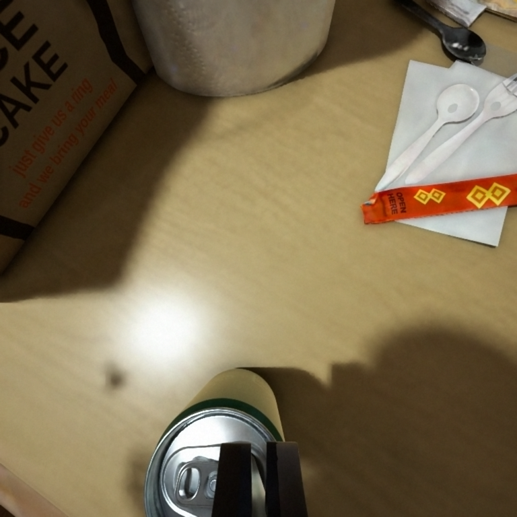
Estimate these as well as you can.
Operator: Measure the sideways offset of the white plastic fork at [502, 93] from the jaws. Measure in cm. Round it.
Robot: 22 cm right.
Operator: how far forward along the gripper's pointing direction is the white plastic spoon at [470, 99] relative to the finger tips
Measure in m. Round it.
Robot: 0.22 m.
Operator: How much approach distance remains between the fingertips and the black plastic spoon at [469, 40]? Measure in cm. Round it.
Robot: 25 cm.
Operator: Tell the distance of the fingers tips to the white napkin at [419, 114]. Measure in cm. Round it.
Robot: 30 cm.
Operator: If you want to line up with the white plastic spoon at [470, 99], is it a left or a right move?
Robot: Right.
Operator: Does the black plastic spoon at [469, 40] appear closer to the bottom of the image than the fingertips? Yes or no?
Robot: No.
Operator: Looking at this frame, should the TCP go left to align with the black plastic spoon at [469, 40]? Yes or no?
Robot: No.
